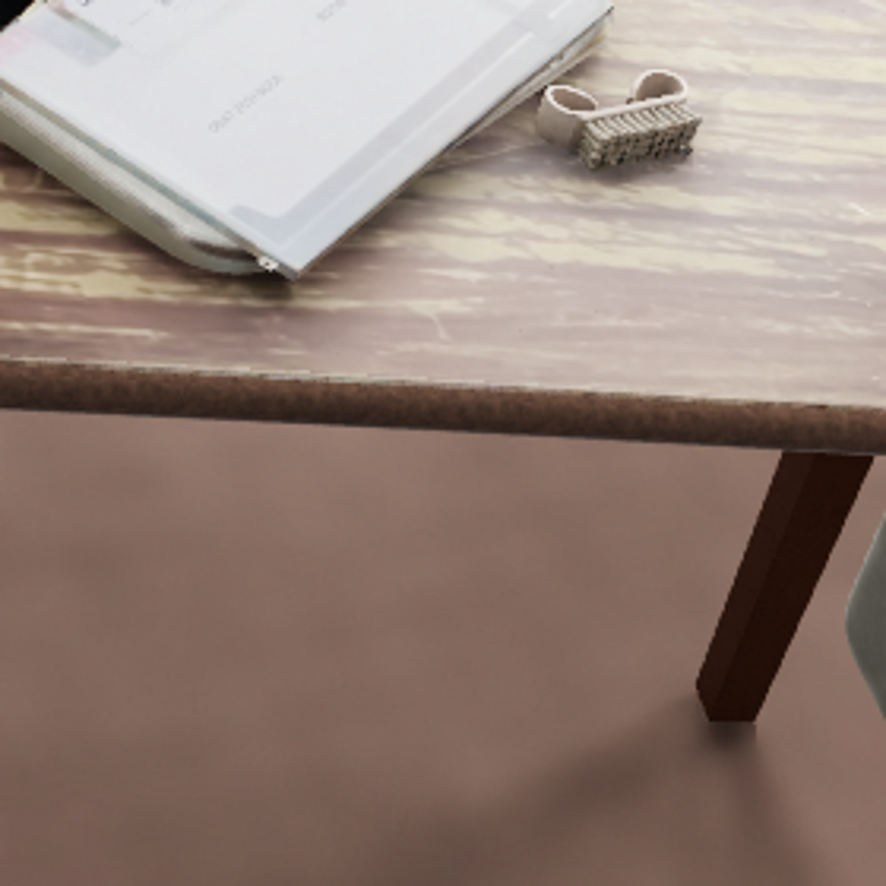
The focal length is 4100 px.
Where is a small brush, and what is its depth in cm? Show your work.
Location: (643, 140)
Endpoints: (538, 135), (689, 110)
Span in the image = sqrt((689 - 538)^2 + (135 - 110)^2) = 153 px
Real span: about 5.9 cm
Distance from the camera = focal length * real span / span in the image = 4100 * 5.9 / 153 = 158.1 cm
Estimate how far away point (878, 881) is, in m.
2.31
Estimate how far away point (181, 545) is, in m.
2.41
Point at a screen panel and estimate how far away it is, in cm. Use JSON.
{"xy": [289, 83], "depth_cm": 148.0}
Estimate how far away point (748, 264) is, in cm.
148.9
